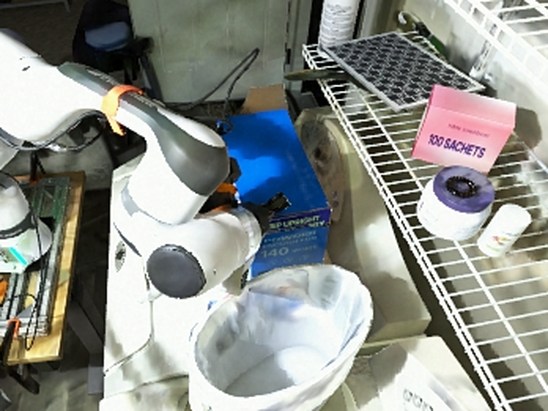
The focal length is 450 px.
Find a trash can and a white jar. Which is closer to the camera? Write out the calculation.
Trash can: at (262, 388), depth ≈ 86.9 cm
White jar: at (436, 213), depth ≈ 71.4 cm
Comparison: 71.4 < 86.9
Answer: white jar
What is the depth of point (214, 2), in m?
2.224
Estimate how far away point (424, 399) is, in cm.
78.5
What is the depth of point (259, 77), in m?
2.564
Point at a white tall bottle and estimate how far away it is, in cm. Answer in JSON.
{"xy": [333, 30], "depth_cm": 104.5}
